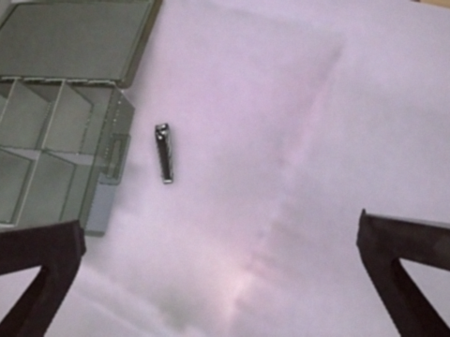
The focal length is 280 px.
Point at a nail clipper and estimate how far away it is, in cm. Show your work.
Location: (162, 140)
Edge pixels: (161, 124), (167, 183)
Apparent size = √((167 - 161)² + (183 - 124)²) = 59 px
Physical size ≈ 5.2 cm
Depth = focal length · physical size / apparent size = 280 · 5.2 / 59 = 24.7 cm
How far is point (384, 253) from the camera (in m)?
0.080
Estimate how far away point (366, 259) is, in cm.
9.0
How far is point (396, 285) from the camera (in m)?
0.076
